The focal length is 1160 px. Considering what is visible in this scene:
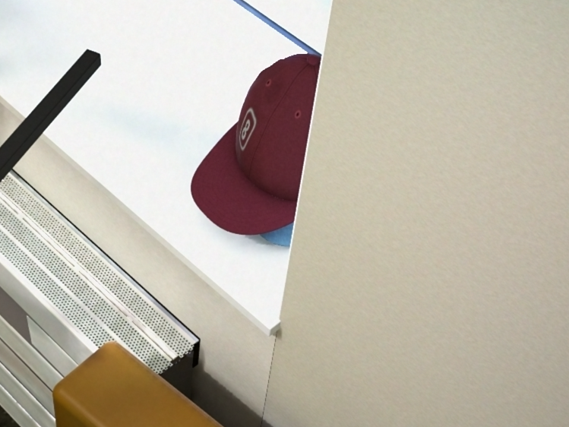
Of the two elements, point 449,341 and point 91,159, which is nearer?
point 449,341

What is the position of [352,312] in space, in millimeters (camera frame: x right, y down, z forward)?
(74, 108, 1270)

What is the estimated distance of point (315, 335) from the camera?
1350mm

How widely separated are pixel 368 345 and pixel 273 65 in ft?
1.269

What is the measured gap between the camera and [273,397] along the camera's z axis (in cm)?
150.3

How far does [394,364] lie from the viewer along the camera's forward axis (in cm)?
126.3

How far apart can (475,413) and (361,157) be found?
297 mm

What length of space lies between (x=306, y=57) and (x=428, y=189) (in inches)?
16.44

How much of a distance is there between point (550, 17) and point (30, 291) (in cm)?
93.5

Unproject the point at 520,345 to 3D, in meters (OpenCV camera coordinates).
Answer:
(0.221, 0.123, 1.095)

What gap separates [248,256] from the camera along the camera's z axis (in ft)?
4.764

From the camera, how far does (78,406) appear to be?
1.377 metres

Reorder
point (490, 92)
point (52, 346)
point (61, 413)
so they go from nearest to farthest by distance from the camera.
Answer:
point (490, 92) → point (61, 413) → point (52, 346)

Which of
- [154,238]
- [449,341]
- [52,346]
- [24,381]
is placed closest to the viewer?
[449,341]

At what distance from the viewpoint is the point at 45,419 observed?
5.973 feet

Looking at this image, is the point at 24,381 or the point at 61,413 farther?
the point at 24,381

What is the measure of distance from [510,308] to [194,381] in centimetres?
67.6

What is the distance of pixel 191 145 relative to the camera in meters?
1.572

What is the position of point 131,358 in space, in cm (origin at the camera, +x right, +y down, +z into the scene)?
(-18.8, 17.9, 142.6)

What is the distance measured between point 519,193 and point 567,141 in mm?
82

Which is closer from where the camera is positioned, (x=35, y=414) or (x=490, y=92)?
(x=490, y=92)

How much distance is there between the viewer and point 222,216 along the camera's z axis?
4.667ft

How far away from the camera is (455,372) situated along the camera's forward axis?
1.191 meters
